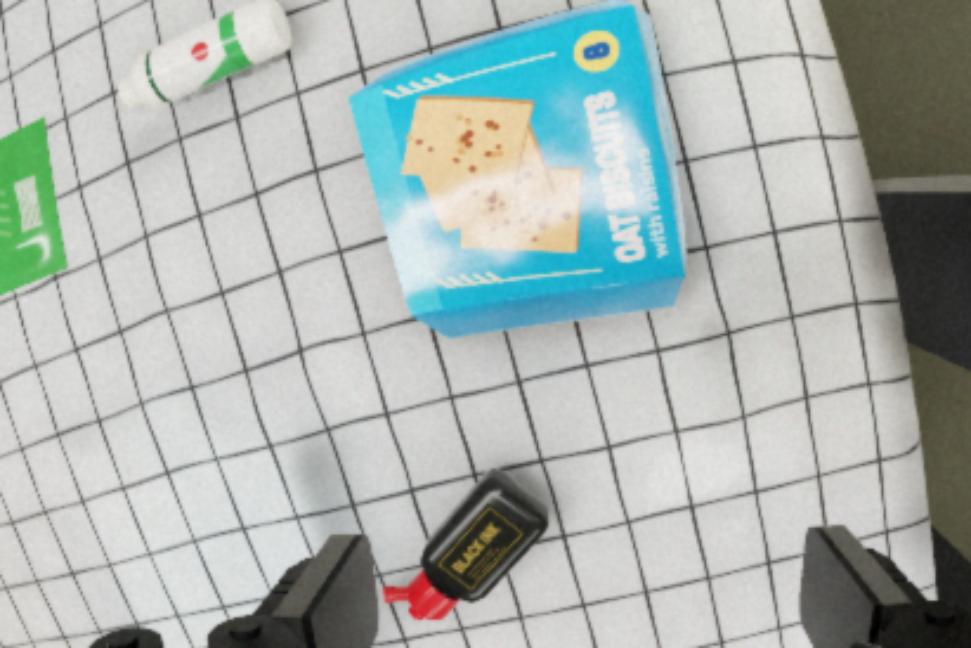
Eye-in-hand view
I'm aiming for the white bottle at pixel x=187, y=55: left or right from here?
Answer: left
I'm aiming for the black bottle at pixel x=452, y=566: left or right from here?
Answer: left
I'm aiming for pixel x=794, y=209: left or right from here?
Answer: right
